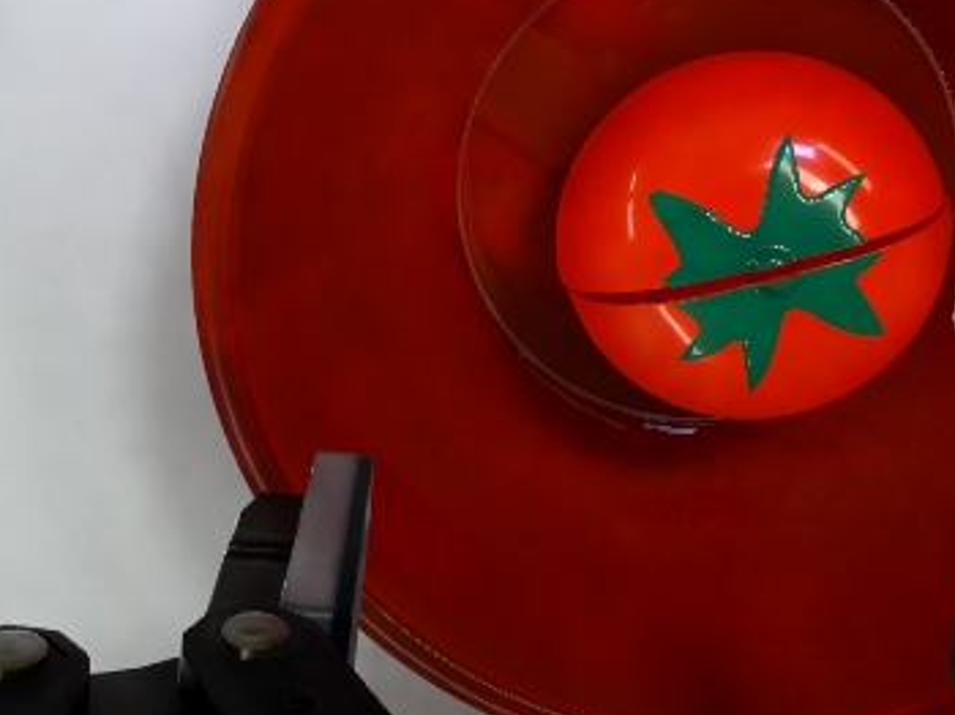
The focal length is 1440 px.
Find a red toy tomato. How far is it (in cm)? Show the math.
Location: (675, 176)
Edges: (559, 207), (908, 120)
Size in the image = √((908 − 559)² + (207 − 120)²) = 360 px
Physical size ≈ 5.3 cm
Distance from the camera = focal length × physical size / size in the image = 1440 × 5.3 / 360 = 21.2 cm
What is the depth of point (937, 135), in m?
0.25
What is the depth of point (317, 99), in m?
0.22
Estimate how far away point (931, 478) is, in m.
0.25
